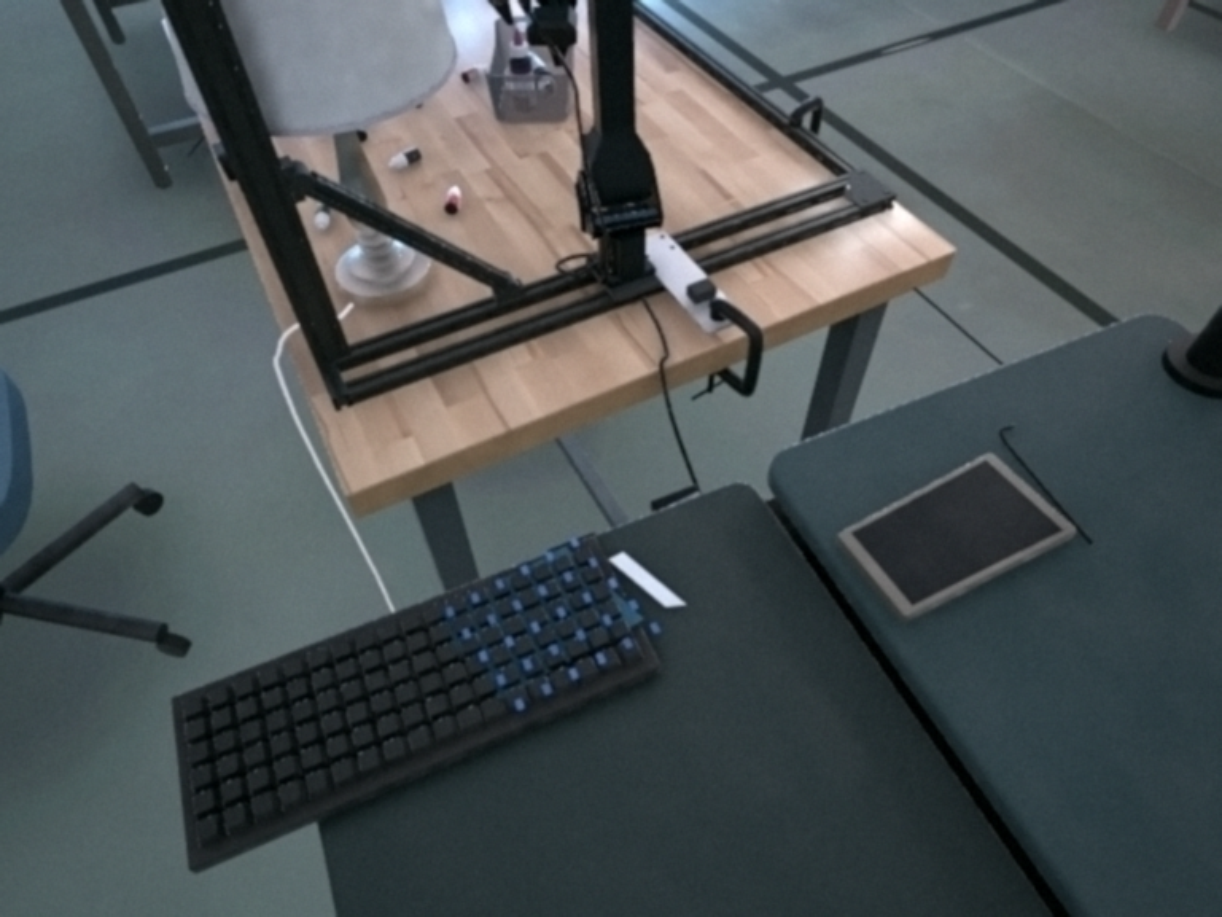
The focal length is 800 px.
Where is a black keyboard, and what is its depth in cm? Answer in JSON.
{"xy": [347, 721], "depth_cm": 61.0}
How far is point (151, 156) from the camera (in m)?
2.371
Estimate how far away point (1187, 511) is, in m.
0.683
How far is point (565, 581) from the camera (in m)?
0.673
